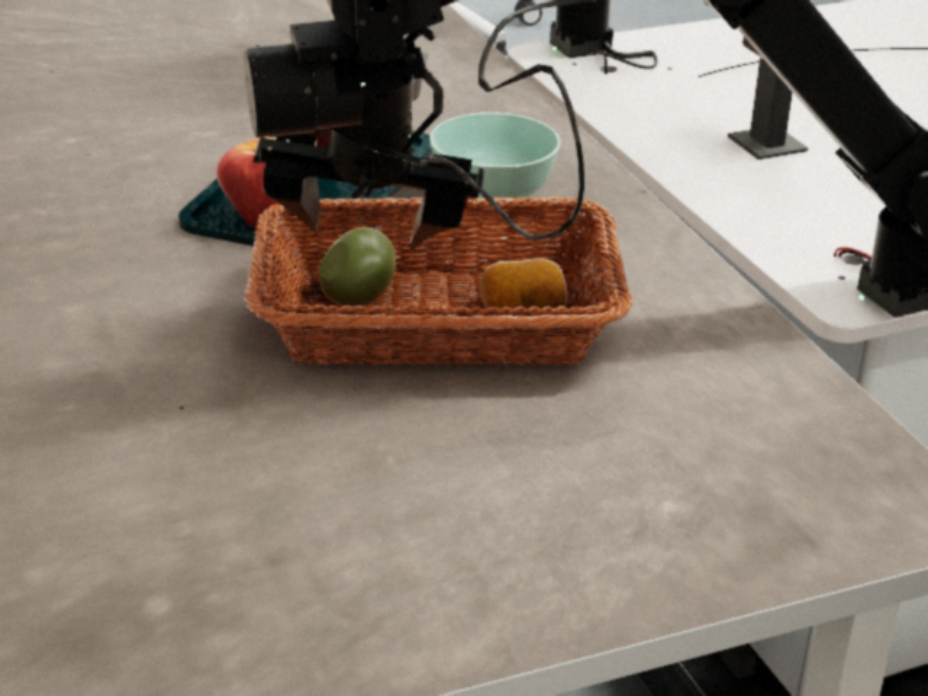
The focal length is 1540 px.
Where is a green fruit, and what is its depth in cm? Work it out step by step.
Pixel: (345, 264)
Edges: (329, 298), (388, 239)
Size in pixels = sqrt((388 - 329)^2 + (298 - 239)^2) = 83 px
Physical size ≈ 7.2 cm
Depth = focal length * physical size / size in pixels = 1540 * 7.2 / 83 = 133.6 cm
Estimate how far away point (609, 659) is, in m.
0.945
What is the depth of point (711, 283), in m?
1.332
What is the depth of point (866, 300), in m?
1.295
